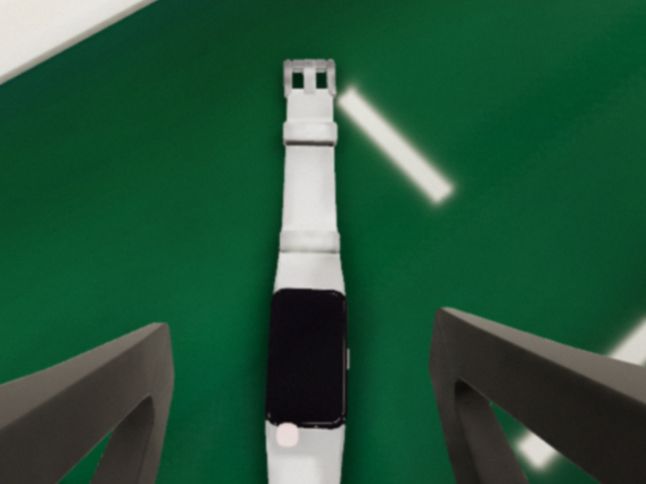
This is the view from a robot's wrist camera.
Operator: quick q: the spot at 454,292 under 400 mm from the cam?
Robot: yes
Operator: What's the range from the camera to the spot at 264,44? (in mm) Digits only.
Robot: 207
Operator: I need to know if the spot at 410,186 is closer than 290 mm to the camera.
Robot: yes
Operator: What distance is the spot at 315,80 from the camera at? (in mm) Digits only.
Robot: 196
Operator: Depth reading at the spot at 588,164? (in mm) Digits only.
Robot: 194
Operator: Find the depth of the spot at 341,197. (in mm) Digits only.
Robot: 183
